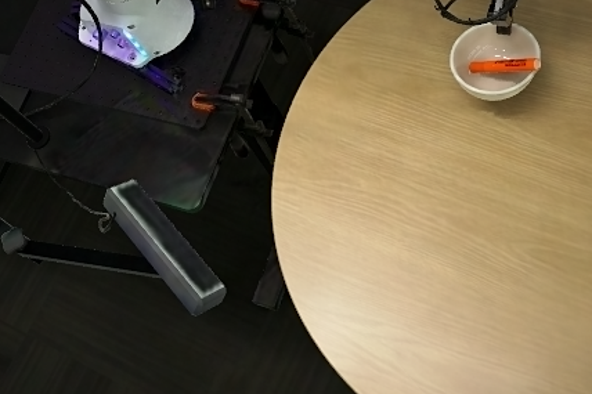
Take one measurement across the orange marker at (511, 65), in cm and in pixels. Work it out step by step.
True size: about 8.8 cm
Endpoints: (484, 67), (540, 63)
Size in the image = sqrt((540 - 484)^2 + (67 - 63)^2) = 56 px
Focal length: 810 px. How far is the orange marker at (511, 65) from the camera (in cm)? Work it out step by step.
Depth = focal length * true size / size in the image = 810 * 8.8 / 56 = 127.3 cm
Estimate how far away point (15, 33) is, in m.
1.609
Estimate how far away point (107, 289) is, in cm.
221.3
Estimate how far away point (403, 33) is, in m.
1.395
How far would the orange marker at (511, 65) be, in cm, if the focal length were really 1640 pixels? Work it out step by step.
Depth = focal length * true size / size in the image = 1640 * 8.8 / 56 = 257.7 cm
